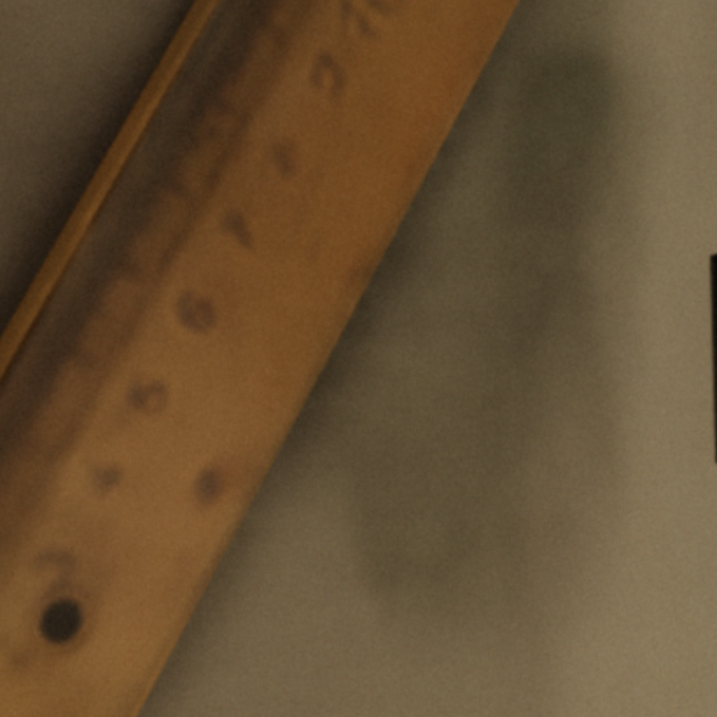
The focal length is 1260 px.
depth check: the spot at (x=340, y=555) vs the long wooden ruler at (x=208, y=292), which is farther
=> Of the spot at (x=340, y=555) and the long wooden ruler at (x=208, y=292), the one sitting further away is the spot at (x=340, y=555).
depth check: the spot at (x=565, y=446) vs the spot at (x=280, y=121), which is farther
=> Of the spot at (x=565, y=446) and the spot at (x=280, y=121), the one sitting further away is the spot at (x=565, y=446).
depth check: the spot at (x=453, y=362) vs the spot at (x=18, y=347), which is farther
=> Of the spot at (x=453, y=362) and the spot at (x=18, y=347), the one sitting further away is the spot at (x=453, y=362).
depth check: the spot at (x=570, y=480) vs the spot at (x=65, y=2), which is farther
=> Of the spot at (x=570, y=480) and the spot at (x=65, y=2), the one sitting further away is the spot at (x=570, y=480).
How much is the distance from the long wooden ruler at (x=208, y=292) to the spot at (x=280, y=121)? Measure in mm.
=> Straight-line distance, the long wooden ruler at (x=208, y=292) to the spot at (x=280, y=121): 20 mm.
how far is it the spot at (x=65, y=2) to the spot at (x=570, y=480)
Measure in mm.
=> The 3D distance between the spot at (x=65, y=2) and the spot at (x=570, y=480) comes to 102 mm.
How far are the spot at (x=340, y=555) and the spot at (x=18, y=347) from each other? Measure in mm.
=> The spot at (x=18, y=347) lies at a distance from the spot at (x=340, y=555) of about 57 mm.
